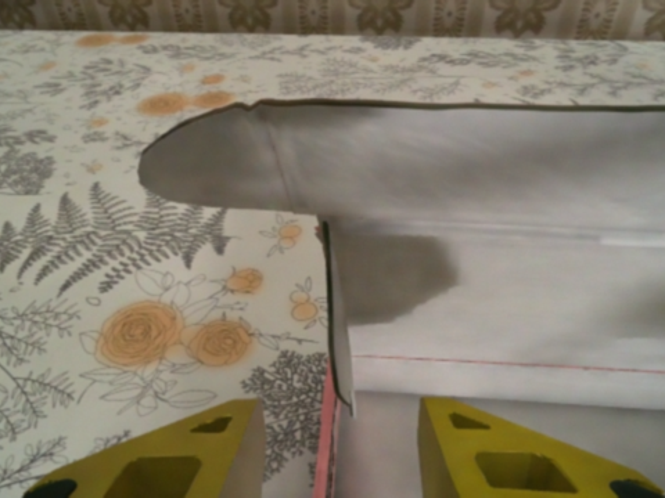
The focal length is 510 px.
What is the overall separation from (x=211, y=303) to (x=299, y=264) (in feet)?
0.169

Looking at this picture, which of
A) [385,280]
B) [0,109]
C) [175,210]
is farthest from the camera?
[0,109]

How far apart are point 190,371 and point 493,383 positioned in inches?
5.14

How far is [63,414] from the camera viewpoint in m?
0.214

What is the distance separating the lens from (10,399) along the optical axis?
220 millimetres

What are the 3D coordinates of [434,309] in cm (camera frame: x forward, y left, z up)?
(12.4, -2.5, -1.5)

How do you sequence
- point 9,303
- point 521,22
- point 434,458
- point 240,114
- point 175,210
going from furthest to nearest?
point 521,22
point 175,210
point 9,303
point 434,458
point 240,114

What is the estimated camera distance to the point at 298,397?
21.7cm

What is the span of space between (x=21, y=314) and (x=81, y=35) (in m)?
0.400

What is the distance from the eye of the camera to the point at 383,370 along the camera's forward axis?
205mm

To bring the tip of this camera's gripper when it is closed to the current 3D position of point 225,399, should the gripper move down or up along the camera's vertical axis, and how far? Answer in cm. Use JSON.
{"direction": "down", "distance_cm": 3.2}

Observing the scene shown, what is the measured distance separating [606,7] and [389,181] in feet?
1.813

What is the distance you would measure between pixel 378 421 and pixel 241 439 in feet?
0.453

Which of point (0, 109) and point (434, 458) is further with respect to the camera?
point (0, 109)

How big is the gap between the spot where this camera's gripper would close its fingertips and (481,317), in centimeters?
4.8

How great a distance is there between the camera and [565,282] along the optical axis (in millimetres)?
98

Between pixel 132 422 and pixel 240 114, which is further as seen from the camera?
pixel 132 422

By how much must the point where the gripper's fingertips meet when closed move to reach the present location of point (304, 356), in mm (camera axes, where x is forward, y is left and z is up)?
(134, 15, -17)

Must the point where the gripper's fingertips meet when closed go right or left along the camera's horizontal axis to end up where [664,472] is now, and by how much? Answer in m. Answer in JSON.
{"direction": "right", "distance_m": 0.120}

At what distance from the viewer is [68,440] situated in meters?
0.205

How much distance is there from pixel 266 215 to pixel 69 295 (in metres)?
0.116

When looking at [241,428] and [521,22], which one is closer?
[241,428]

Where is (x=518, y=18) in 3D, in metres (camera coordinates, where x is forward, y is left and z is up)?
(0.518, -0.187, 0.232)

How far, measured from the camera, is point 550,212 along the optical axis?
0.234 feet

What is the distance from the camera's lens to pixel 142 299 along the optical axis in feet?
0.855

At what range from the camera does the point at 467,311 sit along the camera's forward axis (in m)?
0.124

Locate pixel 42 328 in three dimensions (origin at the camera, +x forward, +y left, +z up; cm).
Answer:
(24.8, 14.3, -3.9)
